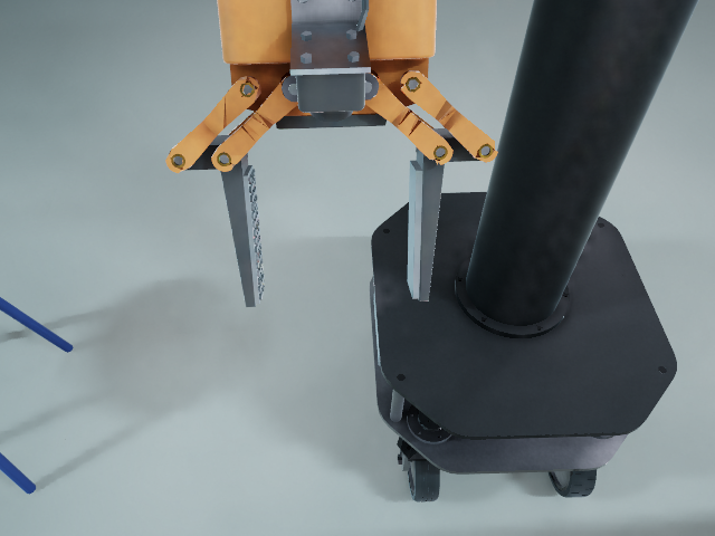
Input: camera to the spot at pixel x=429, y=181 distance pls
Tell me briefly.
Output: The depth is 10 inches.
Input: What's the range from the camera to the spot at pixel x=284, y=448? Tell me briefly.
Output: The spot at pixel x=284, y=448 sits about 49 inches away.
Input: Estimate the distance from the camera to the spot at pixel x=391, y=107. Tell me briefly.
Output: It's roughly 9 inches from the lens.
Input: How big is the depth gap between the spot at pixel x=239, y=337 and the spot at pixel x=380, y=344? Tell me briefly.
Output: The spot at pixel x=239, y=337 is 19 inches farther back.
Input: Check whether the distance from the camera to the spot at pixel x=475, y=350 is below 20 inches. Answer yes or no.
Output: no
